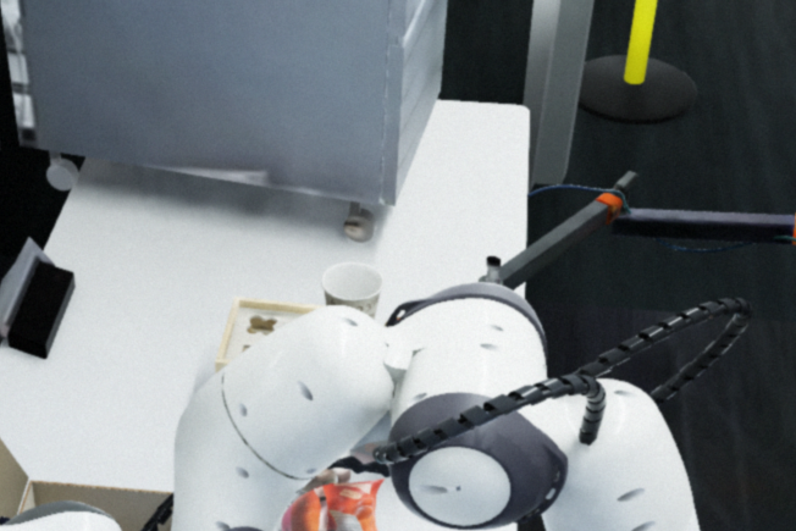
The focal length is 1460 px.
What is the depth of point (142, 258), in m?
2.324
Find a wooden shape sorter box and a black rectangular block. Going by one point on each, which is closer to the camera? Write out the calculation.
Wooden shape sorter box: at (226, 336), depth ~ 194.2 cm
Black rectangular block: at (22, 294), depth ~ 221.2 cm
Compare the depths: 194.2 < 221.2
Answer: wooden shape sorter box
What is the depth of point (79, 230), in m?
2.390
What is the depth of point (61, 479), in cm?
194.9
